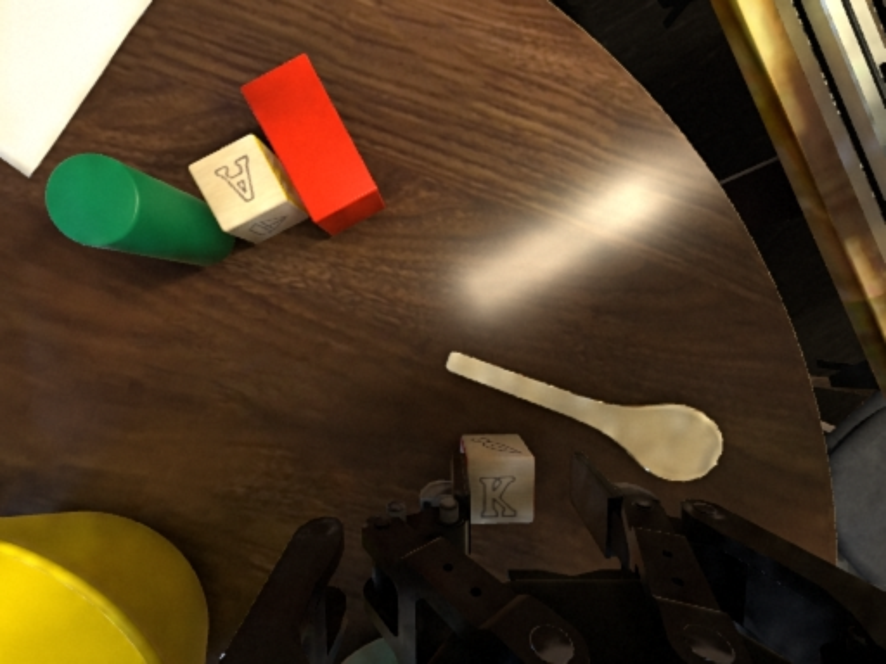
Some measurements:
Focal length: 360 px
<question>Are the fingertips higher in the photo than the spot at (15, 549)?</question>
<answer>Yes</answer>
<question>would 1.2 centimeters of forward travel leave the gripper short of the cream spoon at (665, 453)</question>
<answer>Yes</answer>
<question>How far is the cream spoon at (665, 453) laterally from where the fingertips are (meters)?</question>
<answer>0.084 meters right</answer>
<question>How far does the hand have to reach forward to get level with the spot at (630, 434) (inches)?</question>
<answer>About 0.8 inches</answer>
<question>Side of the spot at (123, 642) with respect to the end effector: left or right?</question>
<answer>Left</answer>
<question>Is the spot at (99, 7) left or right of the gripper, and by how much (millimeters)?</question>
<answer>186 millimeters left</answer>
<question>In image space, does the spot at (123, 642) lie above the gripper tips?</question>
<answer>No</answer>
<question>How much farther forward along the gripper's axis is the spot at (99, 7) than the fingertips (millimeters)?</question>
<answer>About 21 millimeters</answer>
